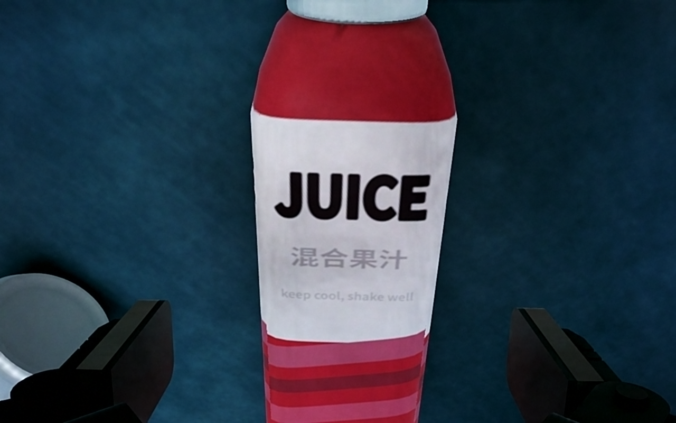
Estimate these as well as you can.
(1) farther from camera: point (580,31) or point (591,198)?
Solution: Point (591,198) is the farther one.
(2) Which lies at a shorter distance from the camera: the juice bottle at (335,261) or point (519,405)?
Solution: Pretty sure it's point (519,405).
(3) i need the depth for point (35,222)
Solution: Point (35,222) sits about 23 cm away.
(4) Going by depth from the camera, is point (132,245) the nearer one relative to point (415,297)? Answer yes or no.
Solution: no
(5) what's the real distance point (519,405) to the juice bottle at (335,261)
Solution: 6 cm
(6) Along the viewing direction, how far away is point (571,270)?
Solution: Looks like 24 cm.
